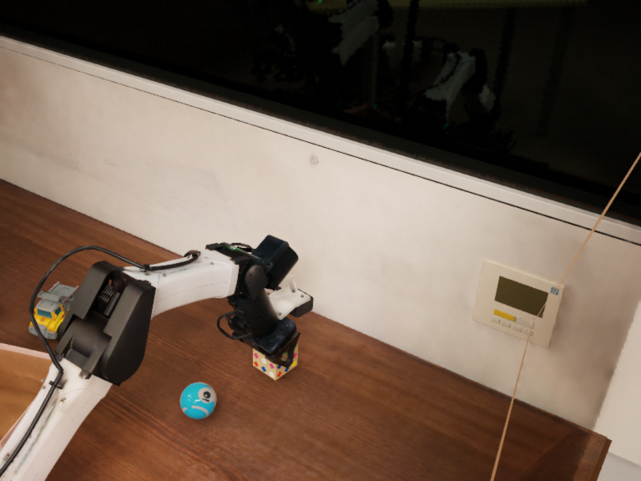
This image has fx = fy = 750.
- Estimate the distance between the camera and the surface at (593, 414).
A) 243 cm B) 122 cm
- B)
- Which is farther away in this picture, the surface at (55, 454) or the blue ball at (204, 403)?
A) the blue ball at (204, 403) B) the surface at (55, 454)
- A)
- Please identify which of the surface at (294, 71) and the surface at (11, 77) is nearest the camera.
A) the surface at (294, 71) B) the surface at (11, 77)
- A)
